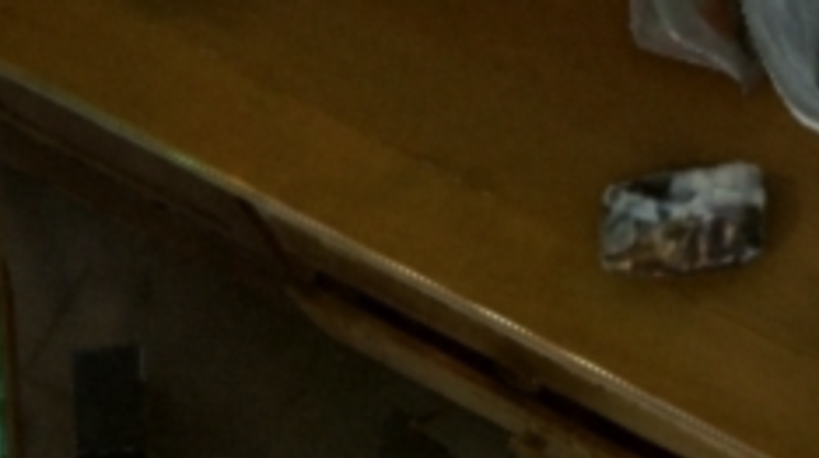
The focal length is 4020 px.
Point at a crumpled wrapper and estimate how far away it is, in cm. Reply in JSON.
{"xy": [677, 225], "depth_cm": 309.3}
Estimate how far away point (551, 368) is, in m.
3.50
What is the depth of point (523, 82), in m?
3.17
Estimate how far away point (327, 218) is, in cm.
317.5
